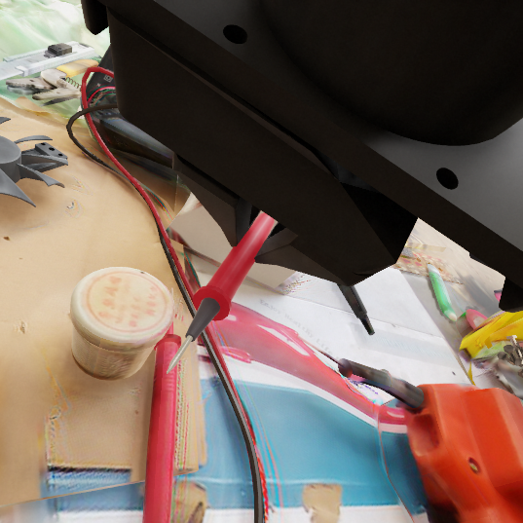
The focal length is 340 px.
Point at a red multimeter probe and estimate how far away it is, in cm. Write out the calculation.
Pixel: (233, 275)
Endpoints: (202, 286), (231, 300)
Span in pixels = sqrt((231 - 202)^2 + (300 - 286)^2) = 32 px
Actual span: about 1.1 cm
Distance from the camera = focal length * actual span / span in pixels = 340 * 1.1 / 32 = 11.7 cm
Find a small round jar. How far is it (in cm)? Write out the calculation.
Pixel: (141, 305)
Endpoints: (122, 266), (122, 378)
Span in pixels = 378 - 266 = 112 px
Actual span: about 5.4 cm
Distance from the camera = focal length * actual span / span in pixels = 340 * 5.4 / 112 = 16.4 cm
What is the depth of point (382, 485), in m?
0.200
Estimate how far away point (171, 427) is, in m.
0.151
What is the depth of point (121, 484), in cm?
13.9
